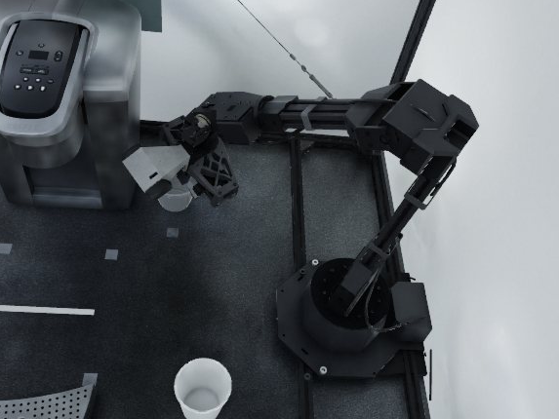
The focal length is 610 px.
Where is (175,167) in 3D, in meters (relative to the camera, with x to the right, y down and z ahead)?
(-0.149, -0.060, 0.862)

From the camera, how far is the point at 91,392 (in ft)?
2.753

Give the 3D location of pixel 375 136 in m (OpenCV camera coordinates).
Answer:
(0.099, -0.075, 0.628)

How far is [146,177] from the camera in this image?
33.27 inches

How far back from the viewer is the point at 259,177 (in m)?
1.167

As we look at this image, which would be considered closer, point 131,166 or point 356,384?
point 131,166

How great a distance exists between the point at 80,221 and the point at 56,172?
9.4 centimetres

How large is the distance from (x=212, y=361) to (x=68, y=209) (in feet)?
1.355

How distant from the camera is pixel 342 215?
1.136 metres

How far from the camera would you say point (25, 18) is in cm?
87.2

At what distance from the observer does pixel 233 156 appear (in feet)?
3.911

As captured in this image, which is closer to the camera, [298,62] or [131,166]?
[131,166]

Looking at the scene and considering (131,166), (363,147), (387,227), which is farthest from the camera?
(131,166)

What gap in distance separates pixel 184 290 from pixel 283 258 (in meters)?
0.180

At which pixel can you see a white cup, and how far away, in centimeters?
[203, 400], 88.0 centimeters

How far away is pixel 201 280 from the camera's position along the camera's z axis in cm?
101.0

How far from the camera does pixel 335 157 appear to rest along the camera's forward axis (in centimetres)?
122.7

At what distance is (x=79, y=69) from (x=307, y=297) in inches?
18.32
